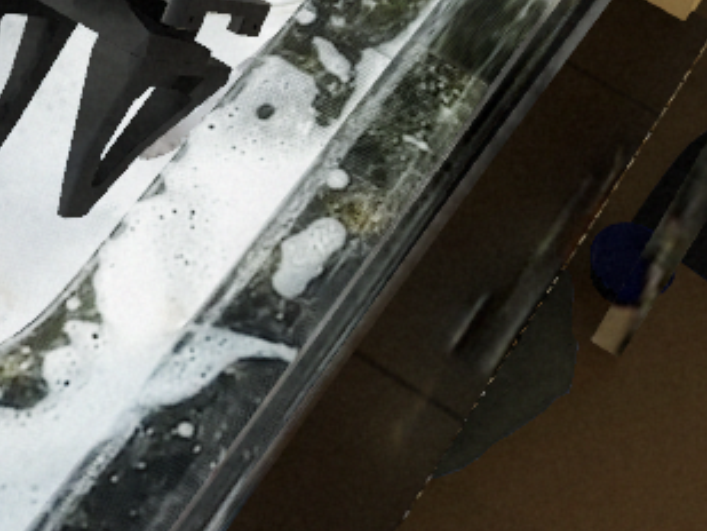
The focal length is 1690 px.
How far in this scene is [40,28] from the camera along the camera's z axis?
0.652 metres

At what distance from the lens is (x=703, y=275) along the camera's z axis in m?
1.844

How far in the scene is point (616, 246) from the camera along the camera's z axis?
1.850m

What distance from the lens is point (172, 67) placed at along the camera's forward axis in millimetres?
593

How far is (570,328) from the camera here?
1.779m

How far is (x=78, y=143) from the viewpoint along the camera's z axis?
60.4 centimetres

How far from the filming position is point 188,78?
61.8 centimetres

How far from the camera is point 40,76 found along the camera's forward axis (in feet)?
2.144
